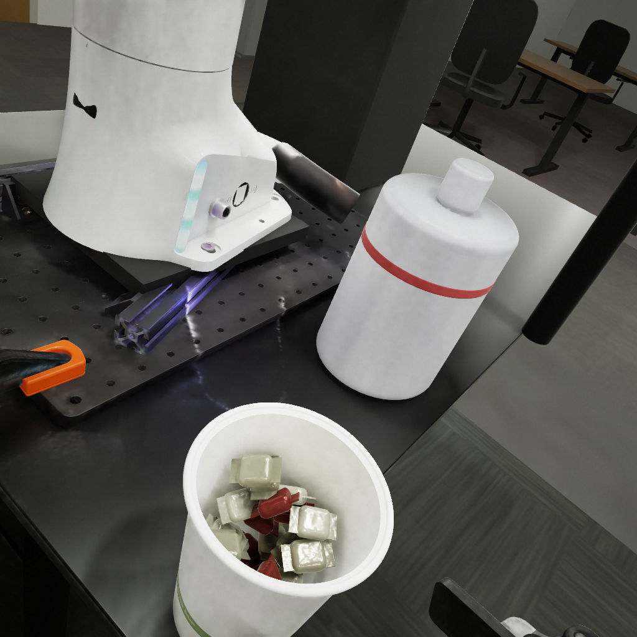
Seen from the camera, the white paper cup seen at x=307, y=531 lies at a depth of 254 millimetres.
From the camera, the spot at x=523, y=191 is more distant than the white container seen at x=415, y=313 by 627 millimetres.
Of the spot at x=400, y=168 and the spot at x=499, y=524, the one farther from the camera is the spot at x=499, y=524.
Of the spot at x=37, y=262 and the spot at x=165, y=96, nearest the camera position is the spot at x=165, y=96.
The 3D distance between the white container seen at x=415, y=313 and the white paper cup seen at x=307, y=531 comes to 197 millimetres.
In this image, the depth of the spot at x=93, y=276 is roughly 447 millimetres.
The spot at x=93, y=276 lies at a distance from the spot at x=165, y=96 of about 159 millimetres.
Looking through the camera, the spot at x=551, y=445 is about 1901 millimetres away.
